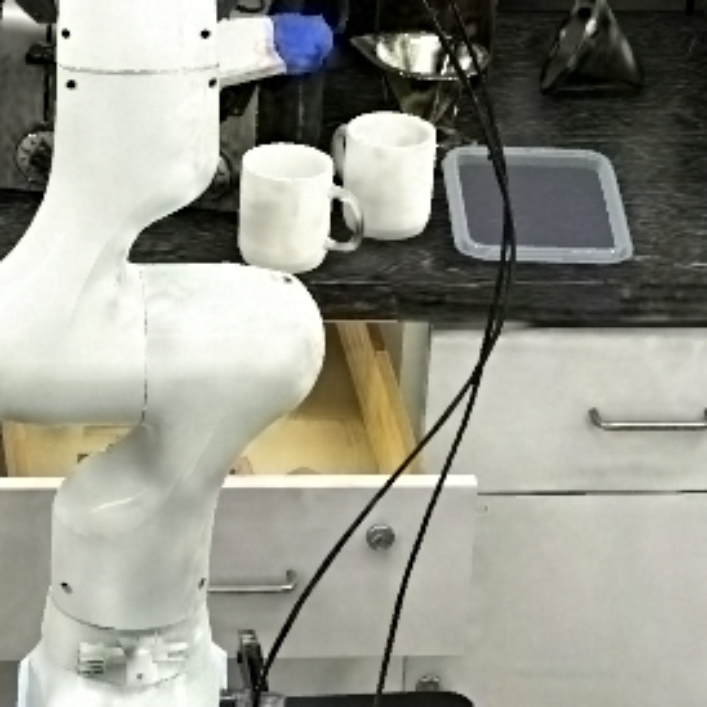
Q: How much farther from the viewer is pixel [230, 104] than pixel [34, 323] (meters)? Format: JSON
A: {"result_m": 0.70}
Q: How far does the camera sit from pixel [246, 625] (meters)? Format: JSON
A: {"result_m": 3.79}
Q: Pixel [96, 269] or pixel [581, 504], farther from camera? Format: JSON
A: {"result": "pixel [581, 504]"}
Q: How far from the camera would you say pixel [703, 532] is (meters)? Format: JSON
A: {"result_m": 4.13}
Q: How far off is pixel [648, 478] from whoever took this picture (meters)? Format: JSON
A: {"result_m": 4.10}
